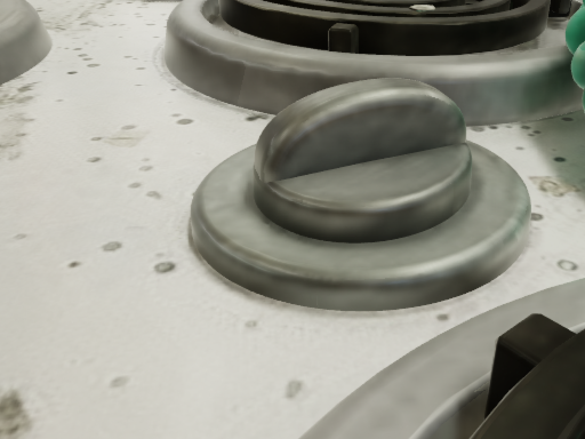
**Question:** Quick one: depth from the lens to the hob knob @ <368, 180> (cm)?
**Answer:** The camera is separated from the hob knob @ <368, 180> by 8.8 centimeters.

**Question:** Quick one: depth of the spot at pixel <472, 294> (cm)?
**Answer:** The camera is separated from the spot at pixel <472, 294> by 8.1 centimeters.

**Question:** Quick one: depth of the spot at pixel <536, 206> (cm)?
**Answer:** The camera is separated from the spot at pixel <536, 206> by 10.1 centimeters.

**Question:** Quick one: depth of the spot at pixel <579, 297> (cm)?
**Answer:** The camera is separated from the spot at pixel <579, 297> by 6.0 centimeters.

